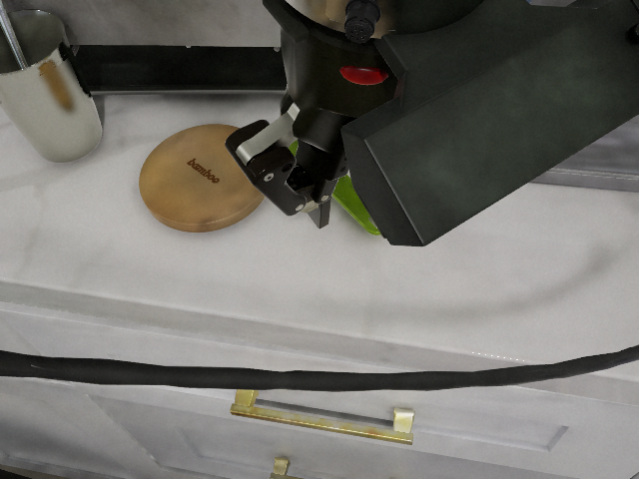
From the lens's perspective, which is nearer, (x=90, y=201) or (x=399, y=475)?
(x=90, y=201)

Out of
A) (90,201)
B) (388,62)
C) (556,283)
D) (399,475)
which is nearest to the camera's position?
(388,62)

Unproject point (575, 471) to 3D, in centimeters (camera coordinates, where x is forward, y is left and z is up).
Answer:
(54.9, -22.3, -20.3)

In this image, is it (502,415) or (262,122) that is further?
(502,415)

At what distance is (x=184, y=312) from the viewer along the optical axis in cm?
41.8

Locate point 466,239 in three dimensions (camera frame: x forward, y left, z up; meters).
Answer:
(0.428, -0.100, 0.000)

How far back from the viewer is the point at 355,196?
0.452 meters

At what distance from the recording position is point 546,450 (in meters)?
0.524

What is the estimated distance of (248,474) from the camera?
2.694 feet

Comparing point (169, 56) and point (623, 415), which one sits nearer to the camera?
point (623, 415)

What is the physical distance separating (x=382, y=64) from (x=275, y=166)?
74mm

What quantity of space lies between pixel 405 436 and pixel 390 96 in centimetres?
32.8

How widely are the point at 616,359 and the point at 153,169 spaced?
13.92 inches

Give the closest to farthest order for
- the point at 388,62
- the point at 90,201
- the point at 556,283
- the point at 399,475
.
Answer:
the point at 388,62 → the point at 556,283 → the point at 90,201 → the point at 399,475

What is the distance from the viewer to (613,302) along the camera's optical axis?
15.50 inches

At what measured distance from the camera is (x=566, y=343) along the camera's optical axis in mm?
380

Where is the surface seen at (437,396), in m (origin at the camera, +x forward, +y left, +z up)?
(0.469, -0.088, -0.117)

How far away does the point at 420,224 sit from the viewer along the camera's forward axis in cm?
18.7

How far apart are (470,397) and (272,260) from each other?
17.7 cm

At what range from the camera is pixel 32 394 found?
0.719 meters

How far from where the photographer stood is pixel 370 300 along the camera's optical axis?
0.407 m

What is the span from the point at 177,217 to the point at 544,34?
0.296 metres

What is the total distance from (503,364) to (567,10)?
9.05 inches
